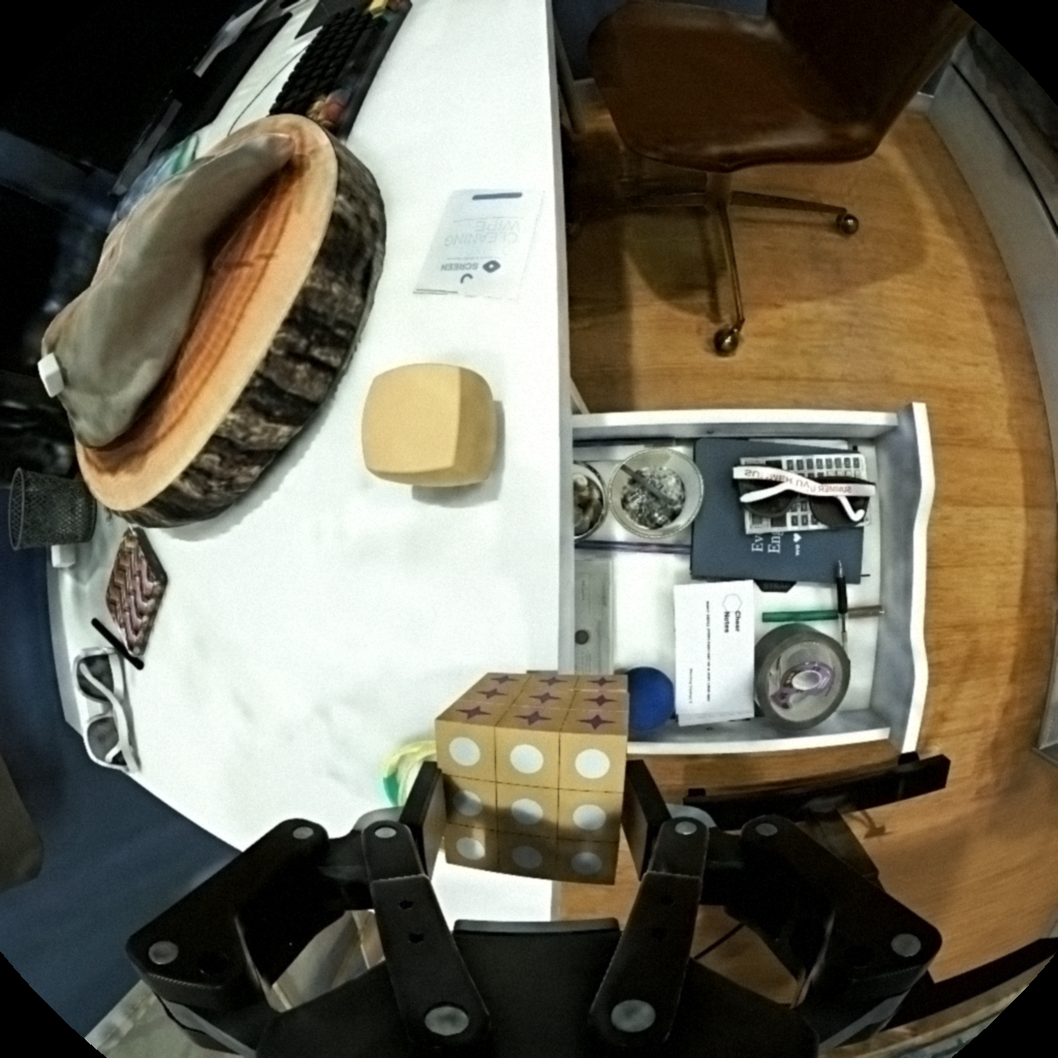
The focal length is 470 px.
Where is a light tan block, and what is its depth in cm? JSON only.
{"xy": [456, 431], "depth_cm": 18.7}
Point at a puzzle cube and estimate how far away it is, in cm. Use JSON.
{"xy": [536, 791], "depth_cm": 12.0}
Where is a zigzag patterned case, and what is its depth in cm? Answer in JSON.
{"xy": [137, 567], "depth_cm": 30.7}
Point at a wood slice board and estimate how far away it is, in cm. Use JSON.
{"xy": [289, 274], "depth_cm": 20.3}
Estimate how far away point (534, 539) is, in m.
0.231
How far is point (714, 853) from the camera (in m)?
0.084
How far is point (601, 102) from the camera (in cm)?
97.5
